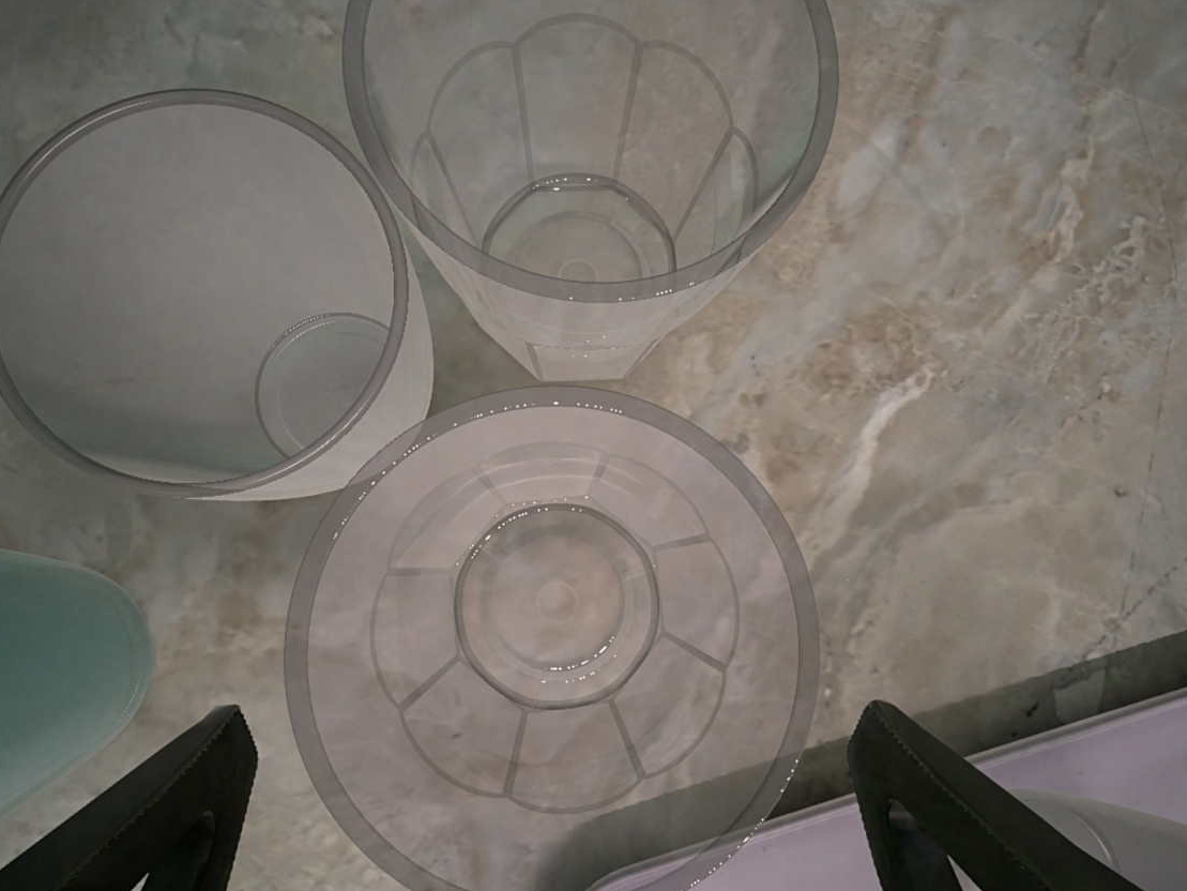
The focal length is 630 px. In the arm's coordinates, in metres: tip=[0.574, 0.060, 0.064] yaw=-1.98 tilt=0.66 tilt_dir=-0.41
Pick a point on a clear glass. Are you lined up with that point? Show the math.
Clear glass: at (117, 274)
Where the gripper would land if lowered straight down: (558, 653)
Offset right in the image ≈ -0.094 m
Offset up in the image ≈ 0.087 m
Image right, in the arm's axes = (cos(yaw), sin(yaw)) = (cos(-1.98), sin(-1.98)) = (-0.398, -0.917)
Image up, in the arm's axes = (-sin(yaw), cos(yaw)) = (0.917, -0.398)
Move = offset right · image right + offset up · image up = -0.094 · (-0.398, -0.917) + 0.087 · (0.917, -0.398) = (0.117, 0.052) m
Goal = tip + move = (0.574, 0.060) + (0.117, 0.052) = (0.691, 0.112) m
Distance to move = √(0.117² + 0.052²) = 0.128 m
Lined up (within 0.02 m)? 0.128 ≥ 0.02, so no
